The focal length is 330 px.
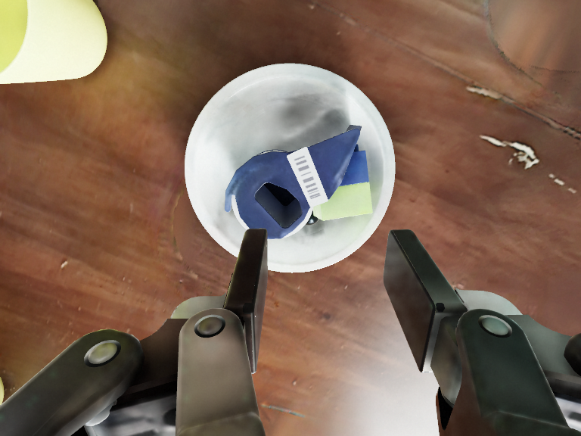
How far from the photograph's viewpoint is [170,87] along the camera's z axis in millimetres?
232

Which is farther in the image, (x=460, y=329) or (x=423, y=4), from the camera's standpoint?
(x=423, y=4)

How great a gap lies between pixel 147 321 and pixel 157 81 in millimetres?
199

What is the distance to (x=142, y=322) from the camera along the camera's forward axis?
29.3cm

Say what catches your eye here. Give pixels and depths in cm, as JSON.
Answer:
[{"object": "blue white container", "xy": [284, 184], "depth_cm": 19.4}]

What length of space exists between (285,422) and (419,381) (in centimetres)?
13.6

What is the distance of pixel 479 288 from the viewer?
27.9 cm

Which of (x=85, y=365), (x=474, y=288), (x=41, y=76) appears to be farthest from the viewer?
(x=474, y=288)

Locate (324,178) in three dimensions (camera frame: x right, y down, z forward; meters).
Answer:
(0.020, -0.023, 0.193)

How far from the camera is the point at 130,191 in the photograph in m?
0.256

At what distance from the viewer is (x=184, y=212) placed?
0.260 metres

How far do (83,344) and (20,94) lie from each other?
0.257 metres

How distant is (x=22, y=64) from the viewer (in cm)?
15.5

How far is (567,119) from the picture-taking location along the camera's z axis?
23.6 centimetres

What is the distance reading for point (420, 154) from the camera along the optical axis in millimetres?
245

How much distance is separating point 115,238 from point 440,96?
0.269m

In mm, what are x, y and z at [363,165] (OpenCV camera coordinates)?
(44, -32, 200)
